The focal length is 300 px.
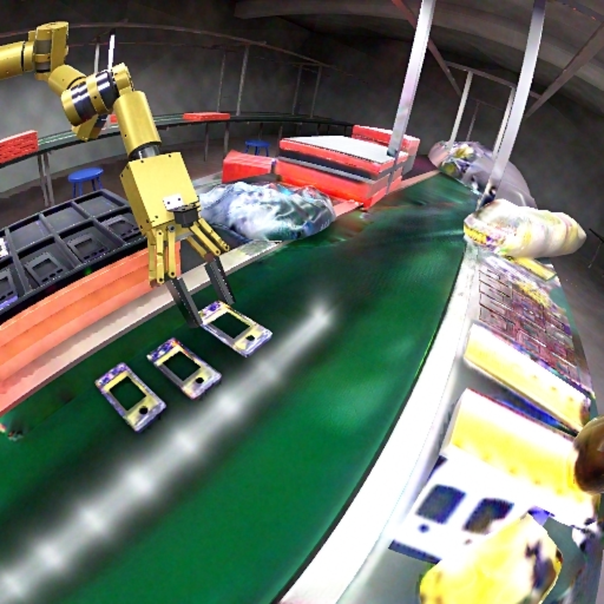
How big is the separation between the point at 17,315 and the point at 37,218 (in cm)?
33.9

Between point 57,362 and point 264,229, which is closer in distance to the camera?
point 57,362

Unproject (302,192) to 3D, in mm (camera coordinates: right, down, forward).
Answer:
(2, -304, 800)

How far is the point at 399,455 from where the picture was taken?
0.309 m

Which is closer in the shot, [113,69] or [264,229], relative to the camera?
[113,69]

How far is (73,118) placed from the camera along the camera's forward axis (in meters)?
0.280

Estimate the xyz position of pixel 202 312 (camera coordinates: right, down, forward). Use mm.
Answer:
(-140, 14, 406)

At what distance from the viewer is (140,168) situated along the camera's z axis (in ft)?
1.035

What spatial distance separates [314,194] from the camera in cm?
81.8

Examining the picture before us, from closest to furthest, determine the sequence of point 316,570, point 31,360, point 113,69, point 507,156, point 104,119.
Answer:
point 316,570 < point 113,69 < point 31,360 < point 104,119 < point 507,156

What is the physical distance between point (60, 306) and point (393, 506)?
491 mm

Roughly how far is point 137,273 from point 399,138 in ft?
3.536

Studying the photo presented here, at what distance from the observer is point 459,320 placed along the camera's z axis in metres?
0.543

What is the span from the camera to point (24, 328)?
0.927 ft

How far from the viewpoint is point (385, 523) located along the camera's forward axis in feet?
0.794

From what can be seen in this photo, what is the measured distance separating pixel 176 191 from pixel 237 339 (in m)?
0.212

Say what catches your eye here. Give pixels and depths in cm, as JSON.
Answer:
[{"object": "black tray", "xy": [30, 237], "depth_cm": 40.8}, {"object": "orange-red block", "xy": [33, 339], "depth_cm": 30.5}]

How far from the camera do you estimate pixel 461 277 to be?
2.269ft
